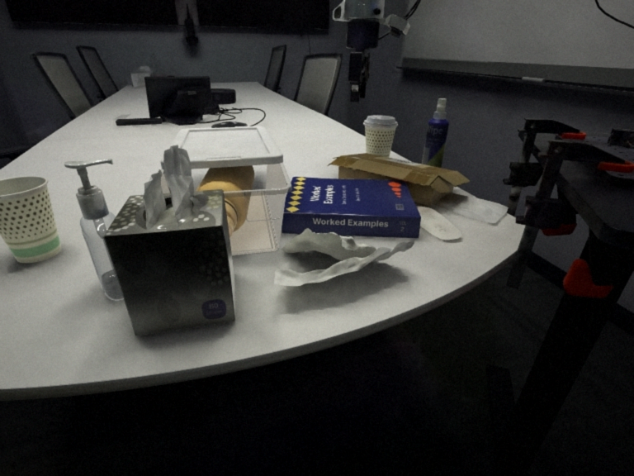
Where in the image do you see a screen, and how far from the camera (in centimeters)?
(181, 97), 147.6 centimeters

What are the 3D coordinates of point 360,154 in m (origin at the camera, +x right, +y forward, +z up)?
(0.111, 0.902, 0.212)

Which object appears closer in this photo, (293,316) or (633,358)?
(293,316)

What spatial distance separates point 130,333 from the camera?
40.6 centimetres

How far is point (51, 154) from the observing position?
1083 millimetres

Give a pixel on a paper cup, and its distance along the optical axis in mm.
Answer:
[19, 197], 487 mm

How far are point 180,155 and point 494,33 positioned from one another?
2081 millimetres

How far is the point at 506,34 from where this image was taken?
179.7 centimetres

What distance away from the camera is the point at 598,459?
0.993 metres

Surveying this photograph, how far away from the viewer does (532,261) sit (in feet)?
6.055

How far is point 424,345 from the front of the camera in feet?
4.488

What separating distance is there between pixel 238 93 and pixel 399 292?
8.136 feet

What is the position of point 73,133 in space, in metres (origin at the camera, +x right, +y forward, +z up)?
(-0.929, 1.345, 0.399)

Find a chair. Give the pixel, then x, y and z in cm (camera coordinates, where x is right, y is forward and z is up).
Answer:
(55, 68), at (-136.7, 184.3, 88.7)

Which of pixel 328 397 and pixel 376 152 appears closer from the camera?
pixel 376 152

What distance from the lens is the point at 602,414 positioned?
1.115 metres

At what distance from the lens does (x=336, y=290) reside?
0.482m

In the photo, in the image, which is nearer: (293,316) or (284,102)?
(293,316)

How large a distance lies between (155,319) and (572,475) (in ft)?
3.849

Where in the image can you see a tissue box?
(182, 270)

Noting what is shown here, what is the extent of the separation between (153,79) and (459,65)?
174.2 cm
